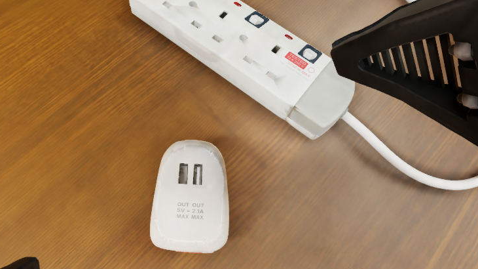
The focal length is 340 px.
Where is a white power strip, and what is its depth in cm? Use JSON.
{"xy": [181, 10], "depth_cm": 28.4}
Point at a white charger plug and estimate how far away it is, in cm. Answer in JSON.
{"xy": [200, 175], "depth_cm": 21.4}
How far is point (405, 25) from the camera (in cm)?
12.3
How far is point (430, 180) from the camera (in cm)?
25.1
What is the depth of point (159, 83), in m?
0.287
